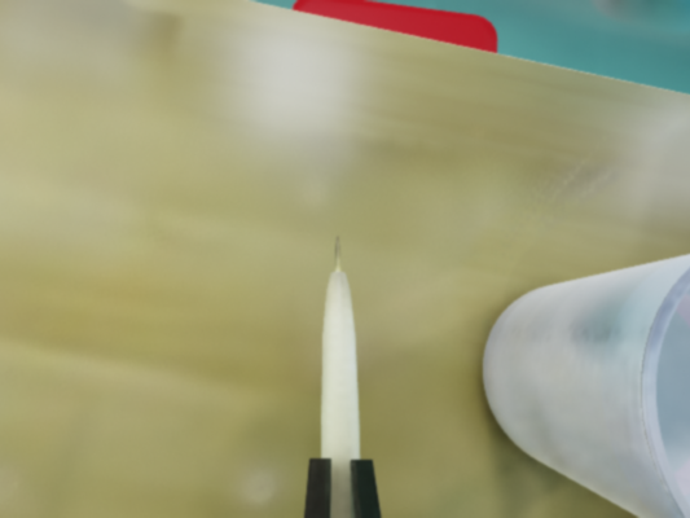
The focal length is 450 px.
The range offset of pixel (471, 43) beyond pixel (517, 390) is 15.1 inches.
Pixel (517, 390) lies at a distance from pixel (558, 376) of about 1.5 inches.
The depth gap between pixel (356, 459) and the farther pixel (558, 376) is 2.0 inches.
